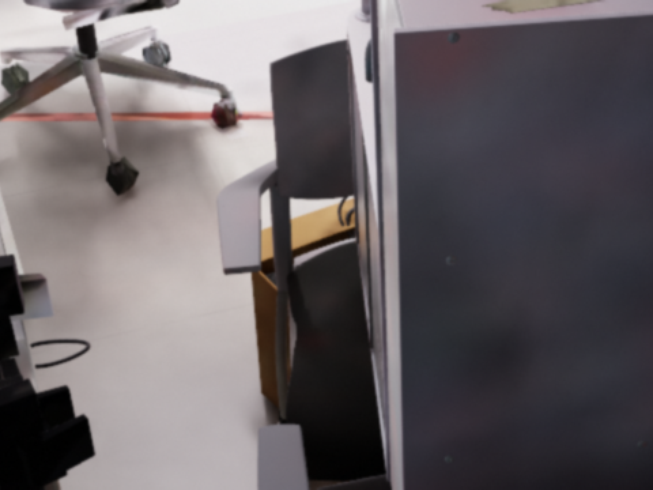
Q1. At what distance from the camera does the spot at pixel <168, 208> appear?
A1. 10.5 ft.

Q2. Which lies at the greater depth: the spot at pixel <354, 146> or the spot at pixel <645, 300>?
A2. The spot at pixel <354, 146>.

Q3. How far away from the viewer does the spot at pixel <459, 70> sit?
A3. 3.7 ft.

Q4. Please compare the spot at pixel <459, 146> and the spot at pixel <231, 312> and say which is nearer to the camera.
A4. The spot at pixel <459, 146>.

Q5. distance from the spot at pixel <645, 300> to the spot at pixel <354, 146>?
A5. 2.7 ft.

Q6. Compute the norm of the vector from the spot at pixel <168, 208> to the spot at pixel <459, 146>.
A6. 6.9 ft.

Q7. Distance of the spot at pixel <123, 413> from the lens?
A7. 8.7 ft.

